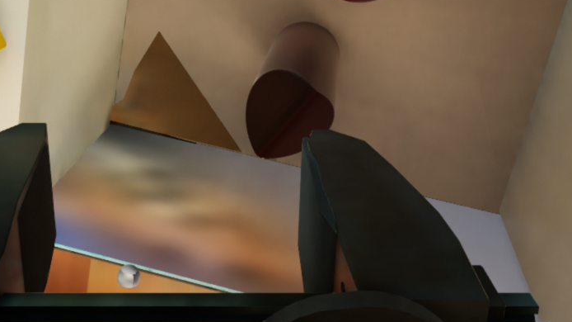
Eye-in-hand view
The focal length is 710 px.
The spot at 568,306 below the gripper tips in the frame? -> Yep
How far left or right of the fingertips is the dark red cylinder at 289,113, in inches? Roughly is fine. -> 1 inch right
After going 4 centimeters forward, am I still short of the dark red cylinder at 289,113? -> Yep
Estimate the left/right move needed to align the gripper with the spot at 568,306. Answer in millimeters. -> 105 millimeters right
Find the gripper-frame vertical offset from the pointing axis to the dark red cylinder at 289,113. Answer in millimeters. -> 13 millimeters down
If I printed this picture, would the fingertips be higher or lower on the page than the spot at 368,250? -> Higher
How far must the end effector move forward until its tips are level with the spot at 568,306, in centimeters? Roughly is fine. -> Approximately 5 centimeters
